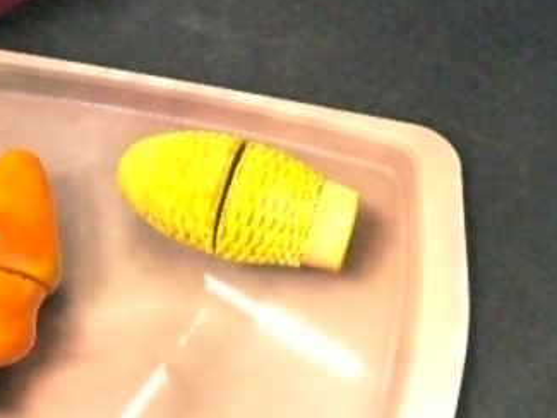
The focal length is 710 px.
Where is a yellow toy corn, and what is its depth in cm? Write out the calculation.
Location: (290, 228)
Edge pixels: (224, 195), (351, 232)
Size in the image = sqrt((351 - 224)^2 + (232 - 195)^2) = 132 px
Actual size: about 3.8 cm
Distance = focal length * actual size / size in the image = 710 * 3.8 / 132 = 20.4 cm
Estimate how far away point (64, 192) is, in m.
0.25
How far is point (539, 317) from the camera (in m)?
0.22
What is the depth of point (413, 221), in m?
0.24
